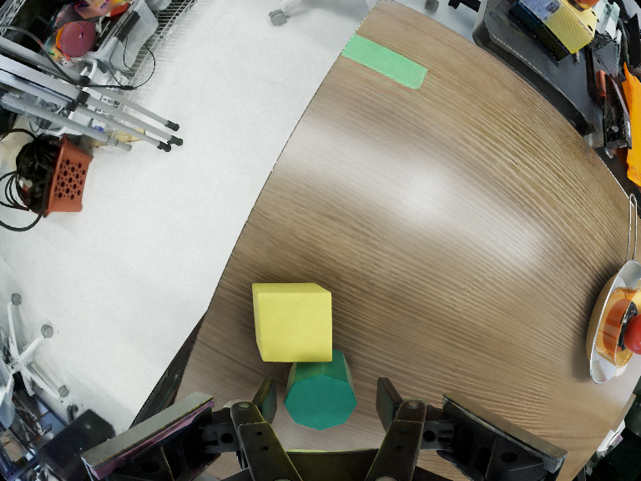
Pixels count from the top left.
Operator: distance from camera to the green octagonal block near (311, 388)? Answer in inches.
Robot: It's 5.0 inches away.
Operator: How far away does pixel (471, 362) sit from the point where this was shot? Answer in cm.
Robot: The camera is 16.9 centimetres from pixel (471, 362).
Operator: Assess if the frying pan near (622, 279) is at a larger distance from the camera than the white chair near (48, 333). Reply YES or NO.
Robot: NO
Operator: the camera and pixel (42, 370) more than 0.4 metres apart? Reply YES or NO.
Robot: YES
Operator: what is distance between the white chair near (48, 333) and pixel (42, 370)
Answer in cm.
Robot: My estimate is 43.0 centimetres.
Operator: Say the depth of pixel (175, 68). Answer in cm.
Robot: It's about 83.7 centimetres away.
